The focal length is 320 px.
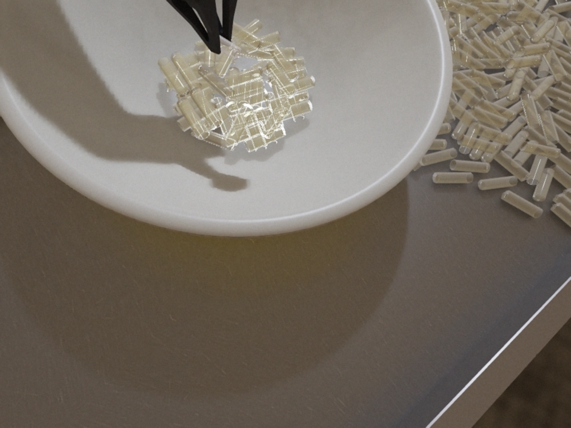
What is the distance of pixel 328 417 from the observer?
317 mm

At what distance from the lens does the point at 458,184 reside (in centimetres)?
42.3

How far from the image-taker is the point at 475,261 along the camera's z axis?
15.44 inches

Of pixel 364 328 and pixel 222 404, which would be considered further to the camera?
pixel 364 328

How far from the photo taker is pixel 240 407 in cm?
30.9

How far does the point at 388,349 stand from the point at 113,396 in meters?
0.280

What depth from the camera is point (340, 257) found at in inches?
14.54

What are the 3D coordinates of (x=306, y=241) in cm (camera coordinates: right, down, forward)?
(2.4, 3.2, 36.9)

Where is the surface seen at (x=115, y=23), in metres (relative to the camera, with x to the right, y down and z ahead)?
(-0.194, -0.217, 0.359)

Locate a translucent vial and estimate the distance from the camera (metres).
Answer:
(240, 31), 0.393 metres

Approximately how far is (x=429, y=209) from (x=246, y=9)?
1.190 ft

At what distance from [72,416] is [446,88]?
0.470 m

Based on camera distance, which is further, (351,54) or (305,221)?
(351,54)

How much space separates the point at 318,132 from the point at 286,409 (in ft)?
0.999

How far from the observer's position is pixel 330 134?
37.0 centimetres

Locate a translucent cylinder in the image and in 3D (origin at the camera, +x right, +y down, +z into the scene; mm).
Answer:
(470, 144), at (243, -92, 415)

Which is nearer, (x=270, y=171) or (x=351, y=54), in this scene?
(x=270, y=171)

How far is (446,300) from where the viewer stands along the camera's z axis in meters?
0.371

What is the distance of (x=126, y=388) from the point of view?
11.81 inches
